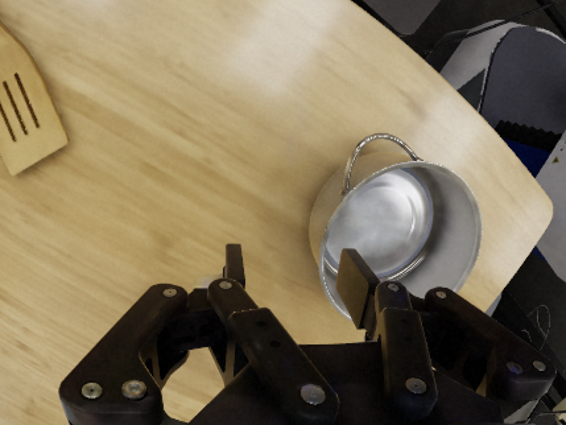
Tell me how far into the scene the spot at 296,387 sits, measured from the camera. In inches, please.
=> About 2.9 in from the camera.
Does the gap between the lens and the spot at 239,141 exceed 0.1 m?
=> Yes
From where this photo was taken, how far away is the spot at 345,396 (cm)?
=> The spot at 345,396 sits about 8.0 cm away.
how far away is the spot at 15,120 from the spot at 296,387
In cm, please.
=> I get 26.2 cm.
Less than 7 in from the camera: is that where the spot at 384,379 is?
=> Yes
